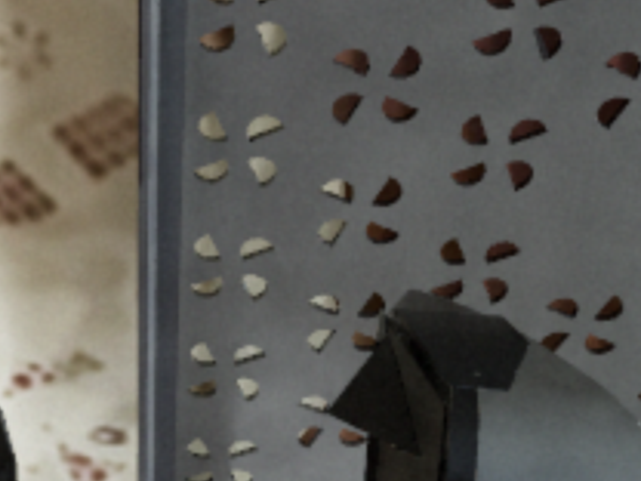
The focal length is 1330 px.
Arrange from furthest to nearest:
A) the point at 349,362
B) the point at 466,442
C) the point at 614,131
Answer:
1. the point at 349,362
2. the point at 614,131
3. the point at 466,442

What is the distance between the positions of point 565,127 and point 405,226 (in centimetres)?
3.2

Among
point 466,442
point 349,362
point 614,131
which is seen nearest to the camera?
point 466,442

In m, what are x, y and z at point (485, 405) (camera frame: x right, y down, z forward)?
(0.015, 0.015, 0.124)

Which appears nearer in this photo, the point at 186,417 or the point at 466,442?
the point at 466,442

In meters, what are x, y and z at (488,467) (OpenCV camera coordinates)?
(0.015, 0.020, 0.121)

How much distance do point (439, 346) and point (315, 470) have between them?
0.151 metres

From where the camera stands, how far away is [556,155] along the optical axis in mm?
236

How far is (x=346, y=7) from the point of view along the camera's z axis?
215 millimetres

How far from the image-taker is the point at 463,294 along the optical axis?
0.252 m

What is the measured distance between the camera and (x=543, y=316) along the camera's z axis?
25.7cm

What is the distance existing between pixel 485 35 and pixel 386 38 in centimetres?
1.6

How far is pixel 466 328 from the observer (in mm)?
135

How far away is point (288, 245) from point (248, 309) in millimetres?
17

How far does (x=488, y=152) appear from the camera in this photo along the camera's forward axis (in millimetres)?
234

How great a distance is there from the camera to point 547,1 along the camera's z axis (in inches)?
8.62

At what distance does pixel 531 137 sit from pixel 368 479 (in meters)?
0.102

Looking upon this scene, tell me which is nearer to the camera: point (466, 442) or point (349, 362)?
point (466, 442)

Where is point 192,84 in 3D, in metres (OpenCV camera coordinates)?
(-0.021, -0.026, 0.220)

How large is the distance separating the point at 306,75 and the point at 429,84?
0.021m

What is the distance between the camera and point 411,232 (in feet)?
0.796

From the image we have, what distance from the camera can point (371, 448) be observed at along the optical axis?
0.476 feet
